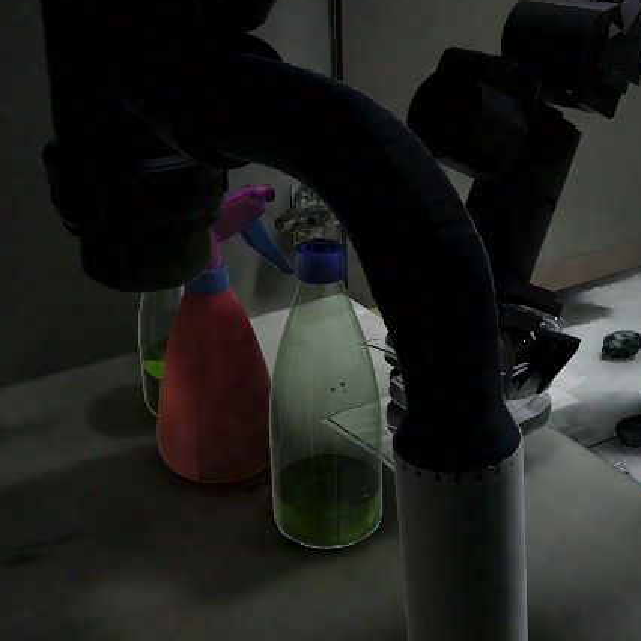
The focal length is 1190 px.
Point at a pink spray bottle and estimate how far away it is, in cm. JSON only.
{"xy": [205, 413], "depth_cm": 79.7}
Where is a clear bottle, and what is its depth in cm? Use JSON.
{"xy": [331, 461], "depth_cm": 72.6}
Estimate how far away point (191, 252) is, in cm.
60.5
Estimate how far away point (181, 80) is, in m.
0.480
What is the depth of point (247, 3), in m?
0.454
